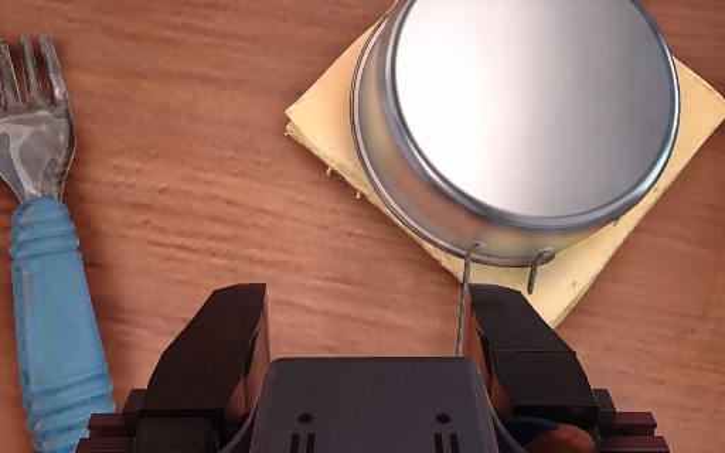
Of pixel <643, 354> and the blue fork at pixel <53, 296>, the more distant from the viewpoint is pixel <643, 354>.
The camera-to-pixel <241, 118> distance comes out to 0.25 m.
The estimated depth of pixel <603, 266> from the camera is 0.25 m.
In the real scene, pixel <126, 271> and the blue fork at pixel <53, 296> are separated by 0.03 m, point to point.
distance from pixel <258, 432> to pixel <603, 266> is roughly 0.18 m
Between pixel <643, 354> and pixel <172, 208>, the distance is 0.15 m.
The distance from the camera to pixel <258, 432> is 0.09 m.
